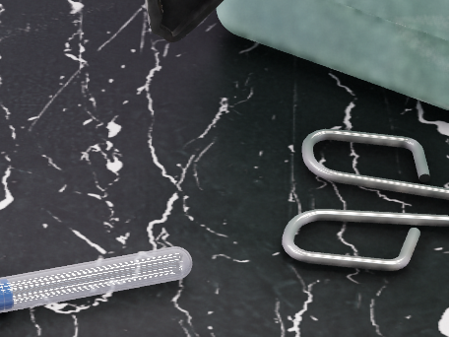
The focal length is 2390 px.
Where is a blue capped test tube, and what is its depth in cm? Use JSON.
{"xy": [69, 285], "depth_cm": 84.3}
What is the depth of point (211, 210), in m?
0.89
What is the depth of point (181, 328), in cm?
84.0
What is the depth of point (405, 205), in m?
0.89
